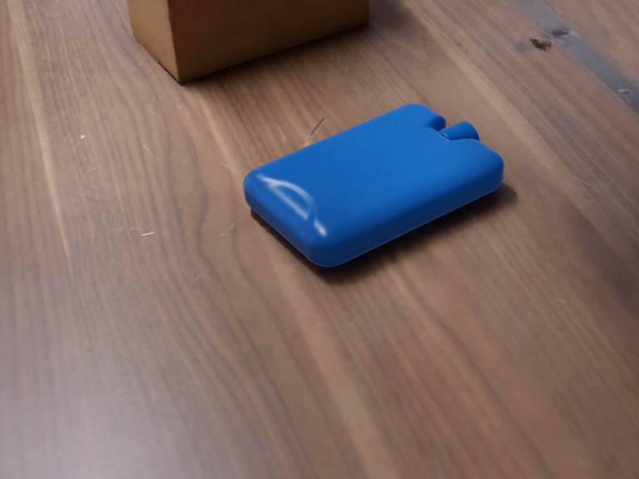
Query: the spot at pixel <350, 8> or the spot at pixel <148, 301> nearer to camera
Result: spot at pixel <148, 301>
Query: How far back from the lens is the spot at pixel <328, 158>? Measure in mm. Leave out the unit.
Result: 671
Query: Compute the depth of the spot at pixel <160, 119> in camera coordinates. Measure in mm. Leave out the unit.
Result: 765
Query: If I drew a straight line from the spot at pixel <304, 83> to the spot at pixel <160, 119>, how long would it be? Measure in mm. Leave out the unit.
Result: 101
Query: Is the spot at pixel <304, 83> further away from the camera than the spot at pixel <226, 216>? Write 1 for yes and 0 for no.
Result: 1
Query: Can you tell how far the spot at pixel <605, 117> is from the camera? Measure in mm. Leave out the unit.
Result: 733
